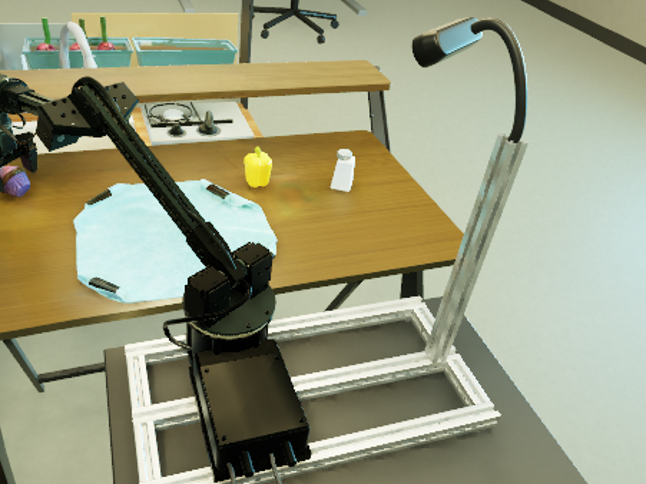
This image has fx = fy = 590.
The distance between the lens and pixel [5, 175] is 0.90 m.
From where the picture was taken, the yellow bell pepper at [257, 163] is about 1.01 m away.
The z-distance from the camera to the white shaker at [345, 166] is 1.04 m.
